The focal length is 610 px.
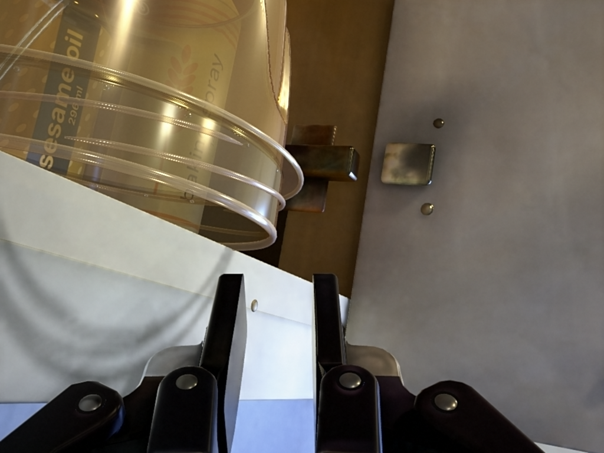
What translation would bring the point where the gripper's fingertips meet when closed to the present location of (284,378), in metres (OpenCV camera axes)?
(0.000, 0.041, 0.082)

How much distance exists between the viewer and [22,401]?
0.132 meters

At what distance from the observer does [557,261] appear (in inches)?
11.22

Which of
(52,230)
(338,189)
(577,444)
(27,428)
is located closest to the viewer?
(27,428)

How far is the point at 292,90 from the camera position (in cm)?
36.9

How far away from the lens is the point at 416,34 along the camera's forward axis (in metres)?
0.336

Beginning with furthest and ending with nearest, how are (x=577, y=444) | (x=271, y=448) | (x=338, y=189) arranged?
(x=271, y=448) → (x=338, y=189) → (x=577, y=444)

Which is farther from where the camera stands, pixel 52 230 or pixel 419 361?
pixel 419 361

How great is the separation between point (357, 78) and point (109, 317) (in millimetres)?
241

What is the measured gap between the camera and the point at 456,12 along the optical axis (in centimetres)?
33.2

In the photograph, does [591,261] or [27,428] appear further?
[591,261]

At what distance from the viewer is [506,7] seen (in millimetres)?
323

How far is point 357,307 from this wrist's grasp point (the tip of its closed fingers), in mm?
146

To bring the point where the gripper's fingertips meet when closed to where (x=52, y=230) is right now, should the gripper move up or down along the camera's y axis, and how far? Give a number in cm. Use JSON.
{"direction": "up", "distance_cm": 2.0}

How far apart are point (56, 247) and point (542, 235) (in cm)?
22.7

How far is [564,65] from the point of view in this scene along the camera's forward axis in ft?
1.003

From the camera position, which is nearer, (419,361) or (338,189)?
(419,361)

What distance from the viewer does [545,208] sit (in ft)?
0.959

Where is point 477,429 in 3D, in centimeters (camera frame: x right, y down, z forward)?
(3.2, 3.8, 11.4)

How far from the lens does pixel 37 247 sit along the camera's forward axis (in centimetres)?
13.3

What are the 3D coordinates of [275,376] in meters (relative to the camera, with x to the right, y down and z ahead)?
(-0.010, 0.059, 0.244)

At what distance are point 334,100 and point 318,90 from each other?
0.50 inches

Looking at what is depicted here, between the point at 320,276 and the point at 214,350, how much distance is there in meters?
0.037

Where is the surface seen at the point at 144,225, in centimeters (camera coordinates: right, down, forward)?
(-4.2, 0.0, 16.5)

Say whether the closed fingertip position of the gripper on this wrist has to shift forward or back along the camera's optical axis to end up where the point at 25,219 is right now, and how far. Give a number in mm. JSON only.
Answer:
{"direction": "back", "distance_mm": 41}

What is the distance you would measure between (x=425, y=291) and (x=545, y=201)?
0.071 metres

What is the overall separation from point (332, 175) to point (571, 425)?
0.164 metres
